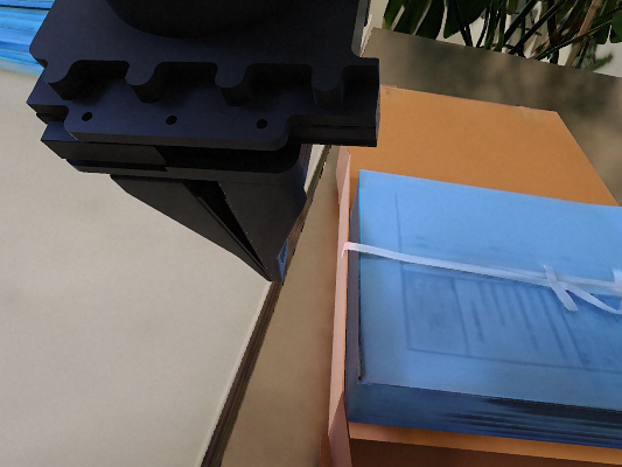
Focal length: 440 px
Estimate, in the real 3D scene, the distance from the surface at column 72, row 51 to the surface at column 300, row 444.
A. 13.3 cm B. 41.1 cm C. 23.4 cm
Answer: C
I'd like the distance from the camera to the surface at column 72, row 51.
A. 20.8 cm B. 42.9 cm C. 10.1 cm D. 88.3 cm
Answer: C
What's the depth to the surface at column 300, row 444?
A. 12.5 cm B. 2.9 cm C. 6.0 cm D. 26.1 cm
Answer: D
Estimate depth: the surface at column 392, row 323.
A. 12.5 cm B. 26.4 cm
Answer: B
